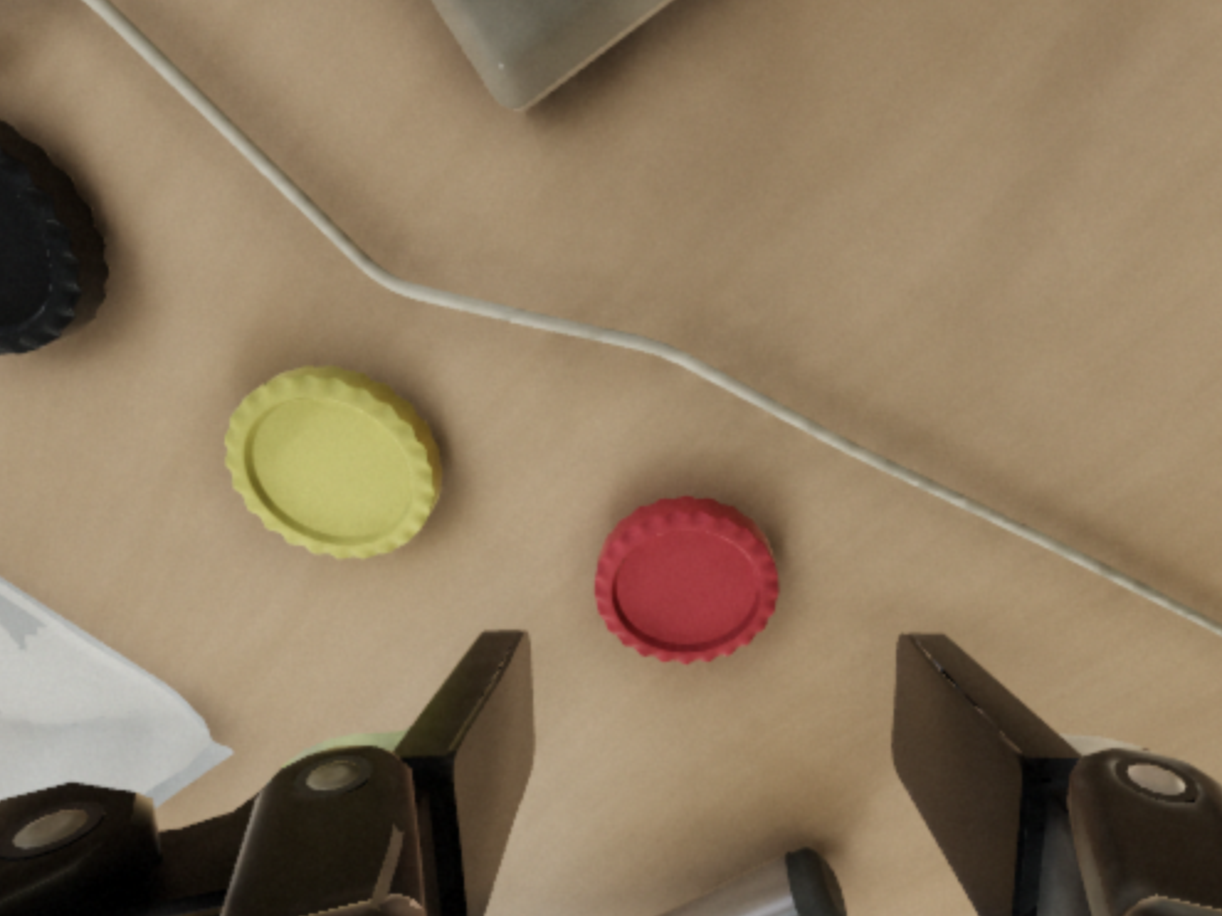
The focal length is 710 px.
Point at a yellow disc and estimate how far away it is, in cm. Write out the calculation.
Location: (366, 490)
Opposite edges: (259, 386), (410, 538)
Apparent size = √((410 - 259)² + (538 - 386)²) = 214 px
True size ≈ 3.1 cm
Depth = focal length · true size / apparent size = 710 · 3.1 / 214 = 10.3 cm
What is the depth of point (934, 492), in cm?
11.5
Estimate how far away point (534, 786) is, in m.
0.155
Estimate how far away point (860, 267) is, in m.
0.102
